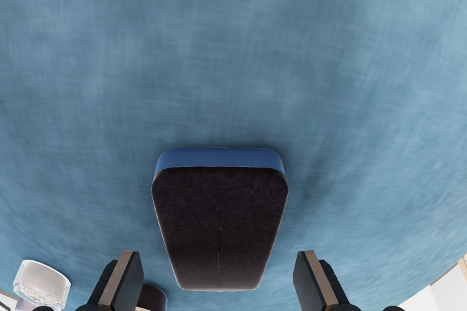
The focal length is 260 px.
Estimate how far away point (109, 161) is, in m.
0.111
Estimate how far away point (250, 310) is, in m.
0.245
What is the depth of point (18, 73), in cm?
8.2
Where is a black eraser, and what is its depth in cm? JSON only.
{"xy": [235, 208], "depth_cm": 9.9}
